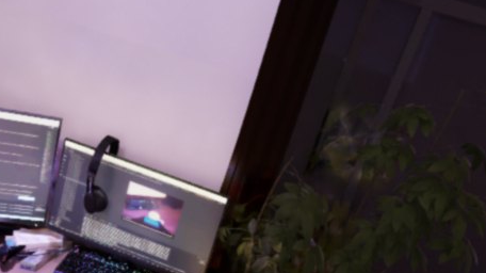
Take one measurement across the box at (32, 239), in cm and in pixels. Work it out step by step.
Real span ≈ 13.9 cm
Edges: (15, 241), (60, 237)
Apparent span = √((60 − 15)² + (241 − 237)²) = 45 px
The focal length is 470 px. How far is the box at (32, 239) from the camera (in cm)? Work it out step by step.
Depth = focal length × real span ÷ apparent span = 470 × 13.9 ÷ 45 = 145.2 cm
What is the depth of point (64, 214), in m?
1.510
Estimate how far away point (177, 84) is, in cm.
140.1
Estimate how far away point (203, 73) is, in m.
1.374
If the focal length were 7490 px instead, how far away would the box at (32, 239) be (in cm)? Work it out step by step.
Depth = focal length × real span ÷ apparent span = 7490 × 13.9 ÷ 45 = 2313.6 cm
